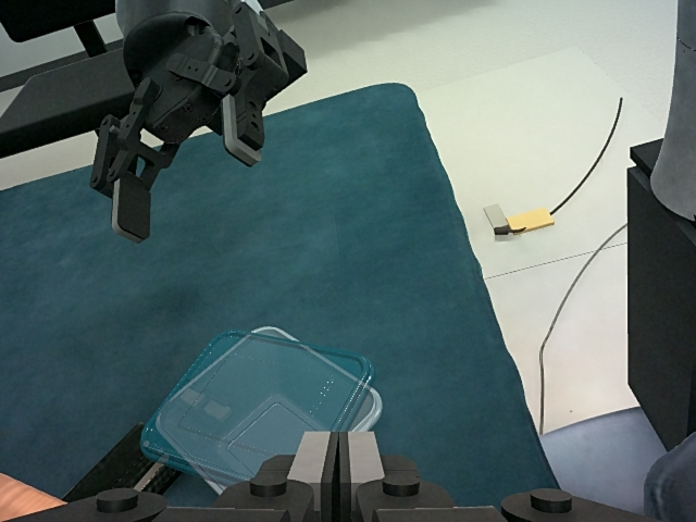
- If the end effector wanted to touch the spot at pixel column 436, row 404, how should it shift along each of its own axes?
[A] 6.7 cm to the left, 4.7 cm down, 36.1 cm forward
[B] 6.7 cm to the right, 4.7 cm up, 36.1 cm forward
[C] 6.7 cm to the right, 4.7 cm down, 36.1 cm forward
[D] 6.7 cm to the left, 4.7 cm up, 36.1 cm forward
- C
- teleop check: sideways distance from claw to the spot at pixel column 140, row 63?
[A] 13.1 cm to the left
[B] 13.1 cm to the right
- A
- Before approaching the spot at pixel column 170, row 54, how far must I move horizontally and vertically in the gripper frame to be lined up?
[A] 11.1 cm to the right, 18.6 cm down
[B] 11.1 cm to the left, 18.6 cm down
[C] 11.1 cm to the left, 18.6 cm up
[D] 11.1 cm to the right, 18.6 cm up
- C
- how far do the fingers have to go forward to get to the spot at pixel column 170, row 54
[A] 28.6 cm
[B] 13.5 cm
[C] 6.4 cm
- A
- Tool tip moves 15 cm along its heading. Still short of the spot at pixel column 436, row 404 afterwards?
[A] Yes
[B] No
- A
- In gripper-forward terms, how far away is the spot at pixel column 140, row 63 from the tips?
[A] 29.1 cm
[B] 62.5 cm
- A
